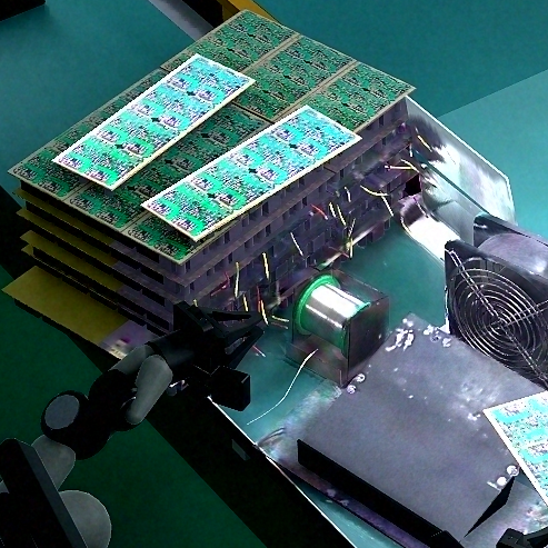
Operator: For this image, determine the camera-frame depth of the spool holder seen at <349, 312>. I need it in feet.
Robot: About 11.5 feet
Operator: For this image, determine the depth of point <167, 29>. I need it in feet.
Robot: About 13.6 feet
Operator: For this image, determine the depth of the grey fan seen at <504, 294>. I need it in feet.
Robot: About 11.0 feet
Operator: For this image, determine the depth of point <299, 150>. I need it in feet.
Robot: About 11.7 feet
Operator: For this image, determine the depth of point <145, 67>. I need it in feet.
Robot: About 13.4 feet
